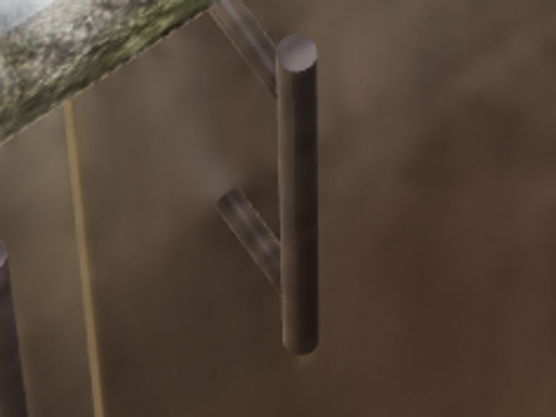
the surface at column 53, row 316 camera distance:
1.78 m
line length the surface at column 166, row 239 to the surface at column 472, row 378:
0.29 m
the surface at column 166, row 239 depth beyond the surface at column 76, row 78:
0.25 m
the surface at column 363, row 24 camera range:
1.74 m
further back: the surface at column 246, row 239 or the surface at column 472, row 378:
the surface at column 472, row 378
